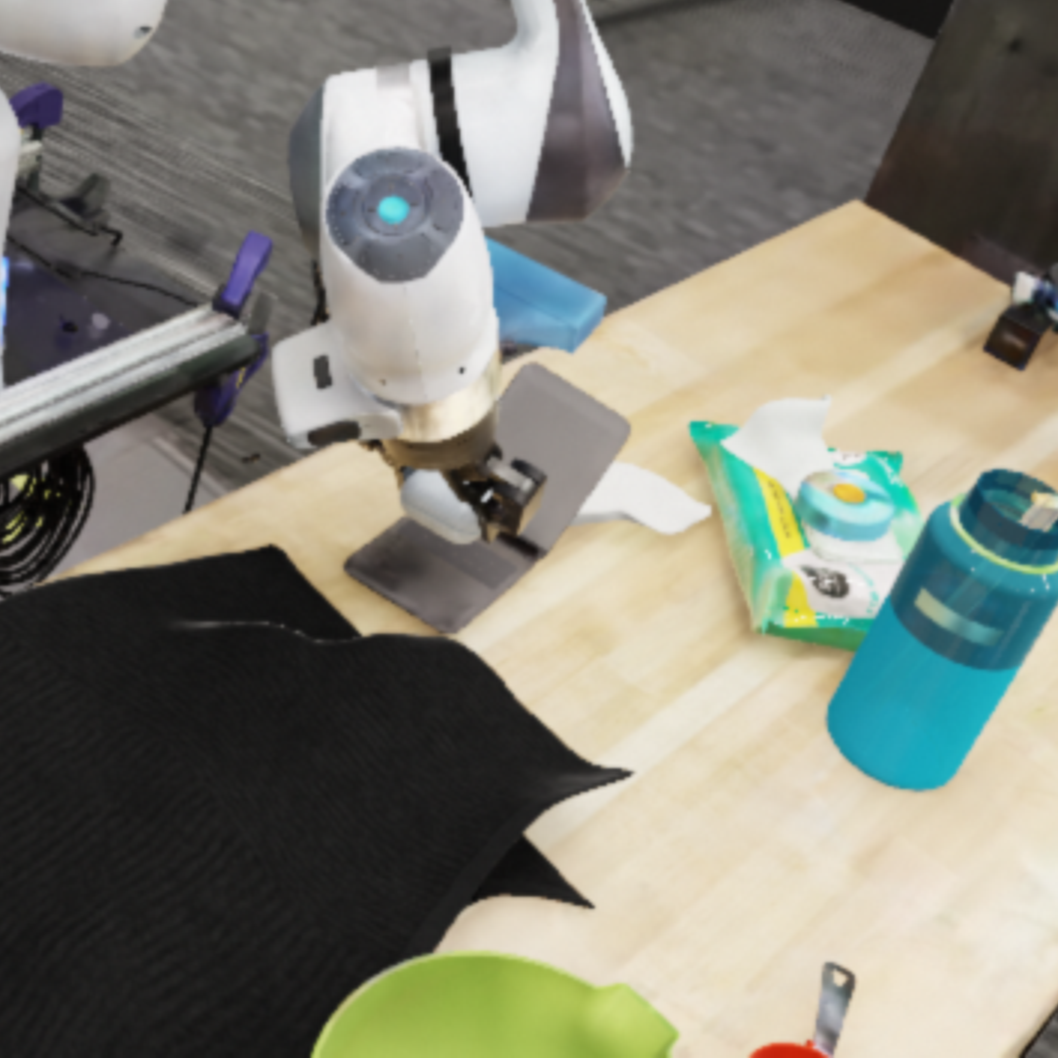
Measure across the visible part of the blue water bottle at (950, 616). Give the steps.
Actual size ≈ 9.0 cm
Edges: (897, 579), (1021, 666)
Size in pixels = √((1021 - 897)² + (666 - 579)²) = 151 px
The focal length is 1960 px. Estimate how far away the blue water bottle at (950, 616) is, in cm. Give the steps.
Distance from the camera = focal length × actual size / size in pixels = 1960 × 9.0 / 151 = 116.8 cm
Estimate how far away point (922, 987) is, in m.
1.123
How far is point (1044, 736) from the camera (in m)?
1.339
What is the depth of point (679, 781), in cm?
121.3
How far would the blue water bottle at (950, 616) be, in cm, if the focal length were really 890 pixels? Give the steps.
Distance from the camera = focal length × actual size / size in pixels = 890 × 9.0 / 151 = 53.0 cm
